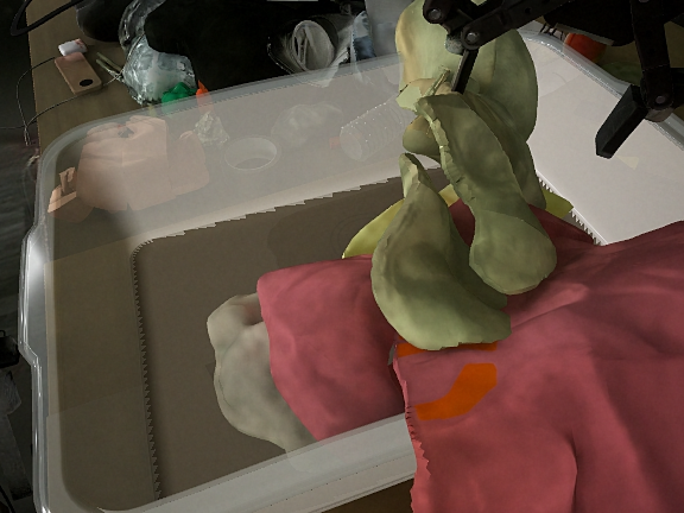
Relative to the camera, pixel (453,147) sits at a depth of 27.7 cm.
In this image, the depth of the tan rectangular block seen at (83,81) is roughly 105.7 cm.
A string stretched from the light green cloth seen at (481,134) to the tan rectangular block seen at (83,81) would measure 99.0 cm.
The distance between the camera and the light green cloth seen at (481,134) comes out to 28.6 cm.
Pixel (309,32) has a depth from the camera of 99.4 cm.
